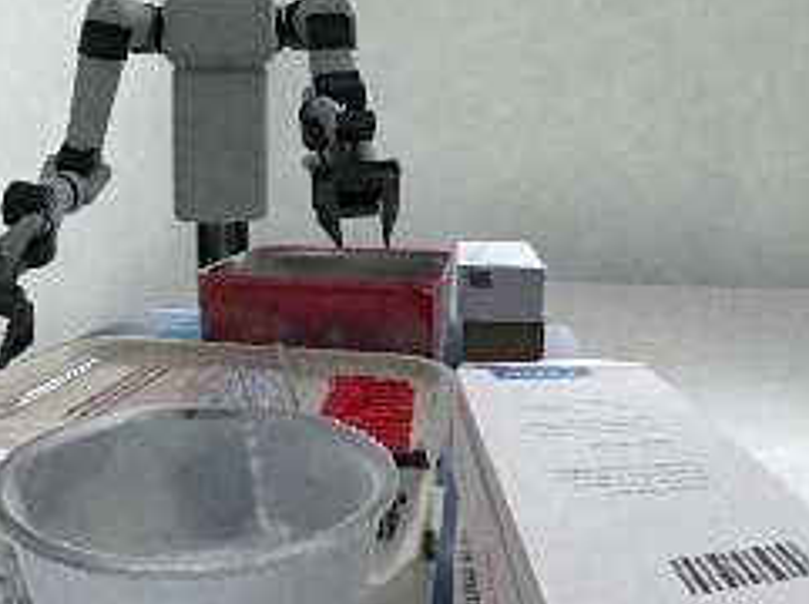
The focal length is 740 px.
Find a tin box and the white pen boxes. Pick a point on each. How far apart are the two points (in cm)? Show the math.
Tin box: pixel (337, 303), depth ≈ 47.9 cm
White pen boxes: pixel (622, 505), depth ≈ 13.4 cm
Offset across the image ≈ 5.3 cm
Depth offset = 47.9 − 13.4 = 34.5 cm
Distance = √(offset across the image² + depth offset²) = √(5.3² + 34.5²) = 34.9 cm
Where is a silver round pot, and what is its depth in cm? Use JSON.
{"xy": [223, 494], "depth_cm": 25.3}
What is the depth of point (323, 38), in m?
1.164
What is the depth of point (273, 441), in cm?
24.8
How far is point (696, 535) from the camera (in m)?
0.119
